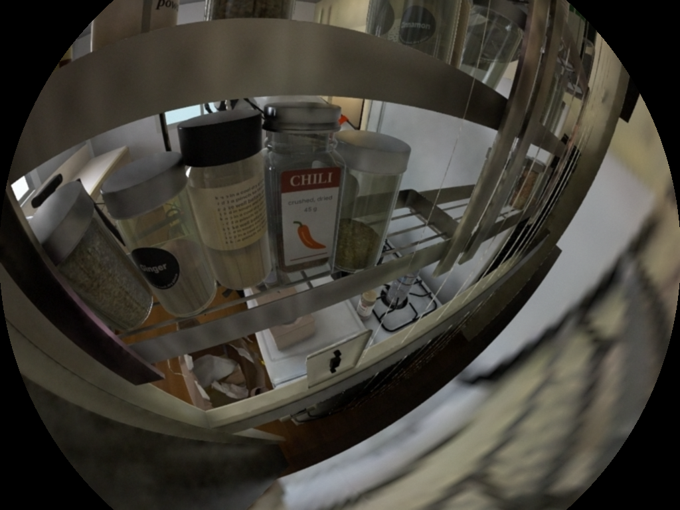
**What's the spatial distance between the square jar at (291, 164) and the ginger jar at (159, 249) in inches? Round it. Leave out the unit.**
3

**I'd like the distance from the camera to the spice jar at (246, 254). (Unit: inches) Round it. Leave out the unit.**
5

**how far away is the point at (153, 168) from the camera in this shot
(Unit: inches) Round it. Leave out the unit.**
3

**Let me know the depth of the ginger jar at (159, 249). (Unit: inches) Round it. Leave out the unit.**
3

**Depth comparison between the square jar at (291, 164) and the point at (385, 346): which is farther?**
point at (385, 346)

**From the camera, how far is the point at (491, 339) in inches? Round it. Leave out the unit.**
66

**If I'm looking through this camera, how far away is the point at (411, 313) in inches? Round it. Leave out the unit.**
30

